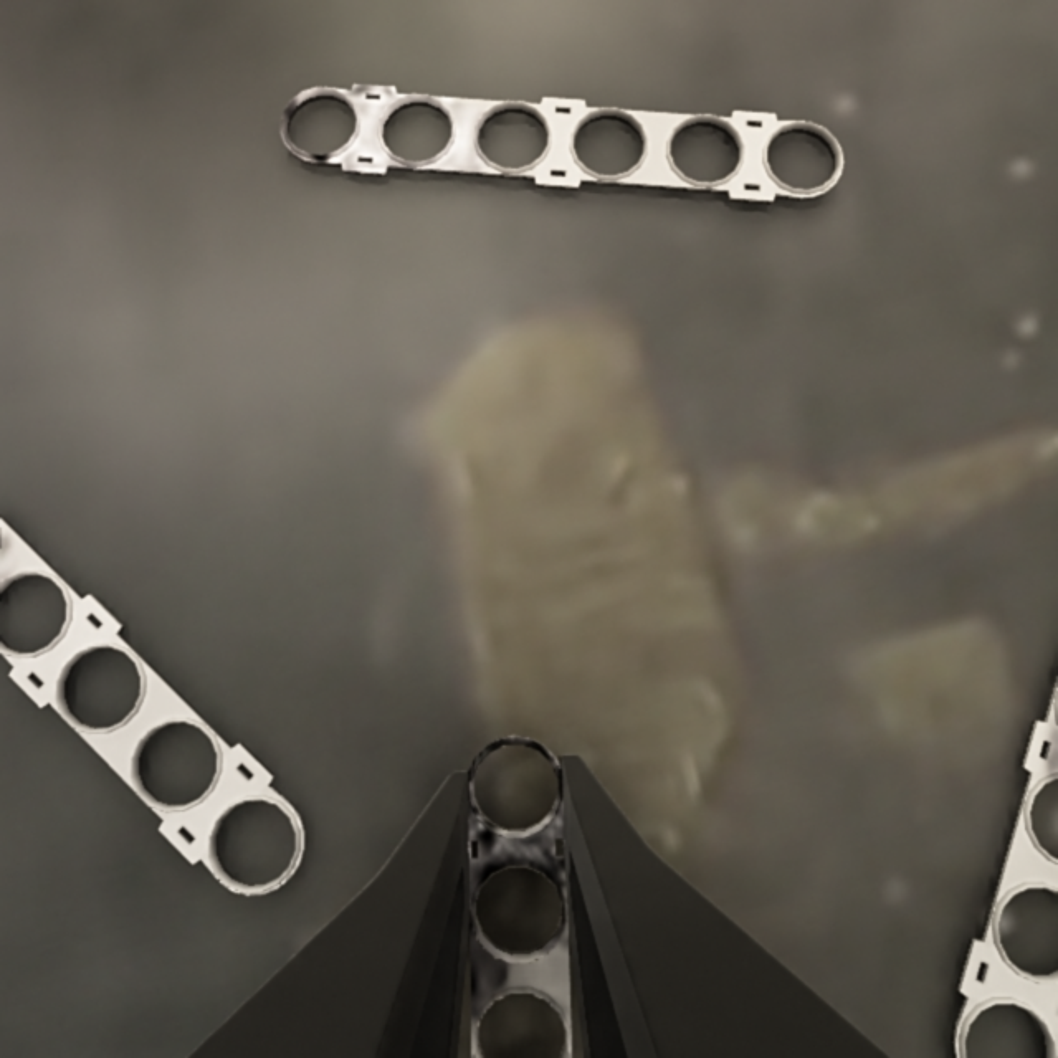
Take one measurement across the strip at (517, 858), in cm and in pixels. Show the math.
True span: about 4.2 cm
Endpoints: (516, 735), (520, 993)
Apparent span = sqrt((520 - 516)^2 + (993 - 735)^2) = 258 px
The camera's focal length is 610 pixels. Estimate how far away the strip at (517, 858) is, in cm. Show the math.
Distance = focal length * true span / apparent span = 610 * 4.2 / 258 = 9.9 cm
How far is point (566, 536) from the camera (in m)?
0.117
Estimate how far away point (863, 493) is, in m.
0.118
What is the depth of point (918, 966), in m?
0.107
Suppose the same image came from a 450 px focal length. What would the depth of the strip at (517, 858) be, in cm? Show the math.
Distance = focal length * true span / apparent span = 450 * 4.2 / 258 = 7.3 cm
